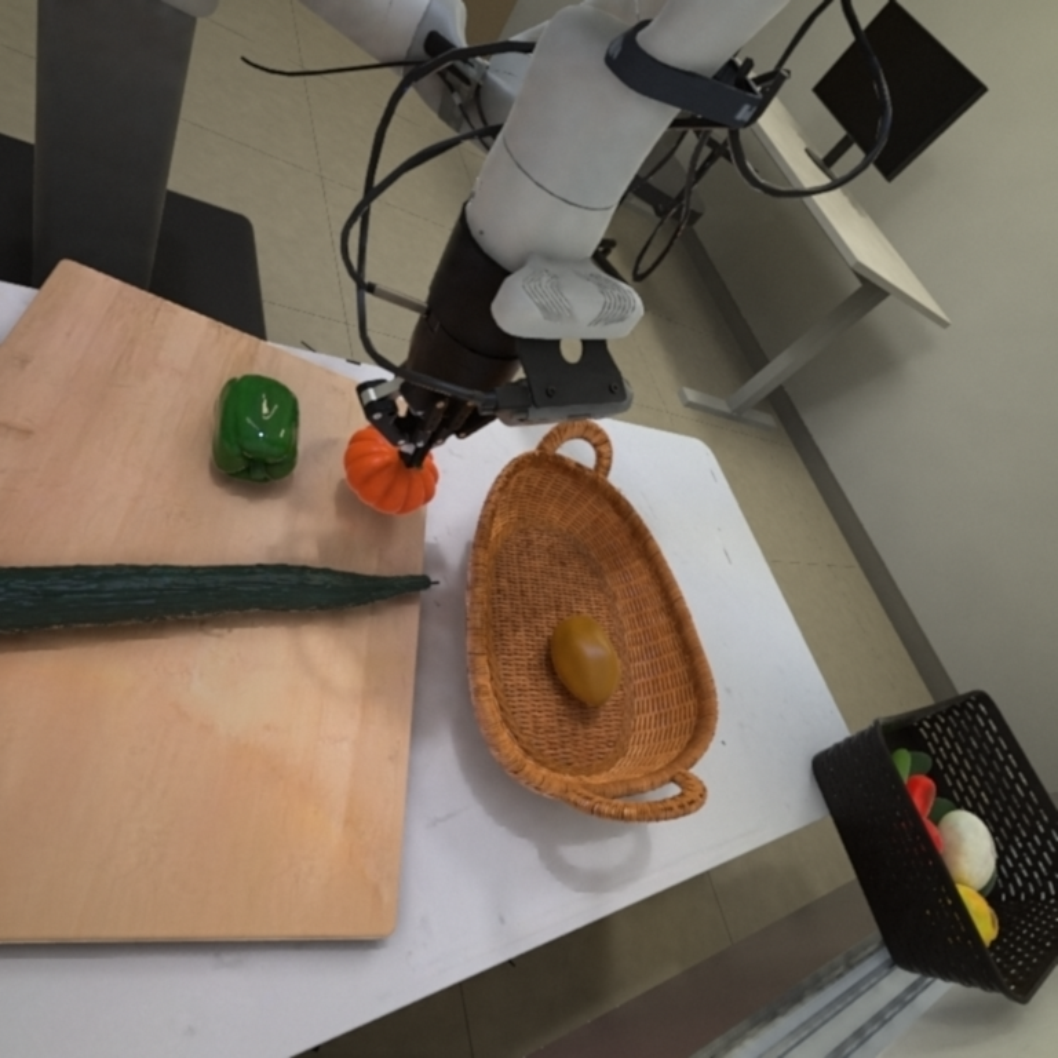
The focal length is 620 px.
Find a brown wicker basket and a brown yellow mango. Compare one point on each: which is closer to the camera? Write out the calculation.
Brown wicker basket: pixel (559, 515), depth ≈ 74.2 cm
Brown yellow mango: pixel (573, 656), depth ≈ 59.9 cm
Compare the depths: 59.9 < 74.2
Closer to the camera: brown yellow mango
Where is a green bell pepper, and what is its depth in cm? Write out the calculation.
Position in the image: (272, 441)
Edge pixels: (252, 481), (260, 374)
Apparent span = sqrt((260 - 252)^2 + (481 - 374)^2) = 107 px
Actual span ≈ 8.9 cm
Distance from the camera = focal length * actual span / apparent span = 620 * 8.9 / 107 = 51.6 cm
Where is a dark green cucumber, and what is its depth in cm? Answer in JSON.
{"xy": [128, 598], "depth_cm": 40.0}
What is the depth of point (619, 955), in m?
1.11
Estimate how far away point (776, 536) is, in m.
2.26
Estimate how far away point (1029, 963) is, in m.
0.67
